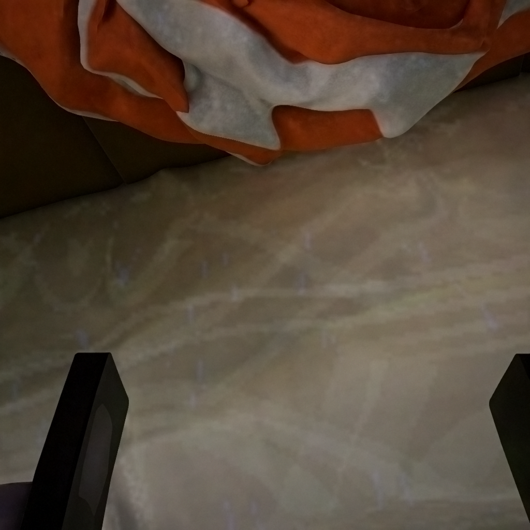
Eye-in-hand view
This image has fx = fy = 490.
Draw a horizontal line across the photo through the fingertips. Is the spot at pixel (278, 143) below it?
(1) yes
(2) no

2

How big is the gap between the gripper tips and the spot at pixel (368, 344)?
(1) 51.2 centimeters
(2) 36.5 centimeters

2

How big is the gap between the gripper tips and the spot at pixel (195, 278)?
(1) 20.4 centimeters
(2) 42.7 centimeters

2

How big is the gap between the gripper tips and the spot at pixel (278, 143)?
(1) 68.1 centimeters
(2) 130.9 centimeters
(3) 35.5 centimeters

3

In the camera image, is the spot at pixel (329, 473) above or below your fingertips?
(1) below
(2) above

1

